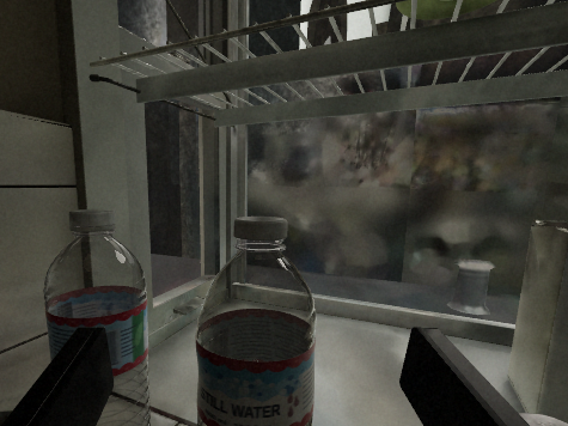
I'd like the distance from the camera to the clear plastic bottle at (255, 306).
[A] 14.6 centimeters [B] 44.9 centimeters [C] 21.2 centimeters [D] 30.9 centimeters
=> A
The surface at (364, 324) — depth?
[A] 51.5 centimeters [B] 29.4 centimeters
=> A
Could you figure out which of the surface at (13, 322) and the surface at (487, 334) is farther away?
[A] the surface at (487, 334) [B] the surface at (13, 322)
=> A
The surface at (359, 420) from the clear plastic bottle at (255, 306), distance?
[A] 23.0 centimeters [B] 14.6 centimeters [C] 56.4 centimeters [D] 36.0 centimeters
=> A
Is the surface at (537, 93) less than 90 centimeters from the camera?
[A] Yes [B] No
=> A
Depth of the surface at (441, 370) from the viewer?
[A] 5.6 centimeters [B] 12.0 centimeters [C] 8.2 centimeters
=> C
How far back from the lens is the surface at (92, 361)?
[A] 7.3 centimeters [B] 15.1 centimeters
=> A
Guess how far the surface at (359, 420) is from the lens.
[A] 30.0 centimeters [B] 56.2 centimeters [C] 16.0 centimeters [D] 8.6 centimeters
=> A
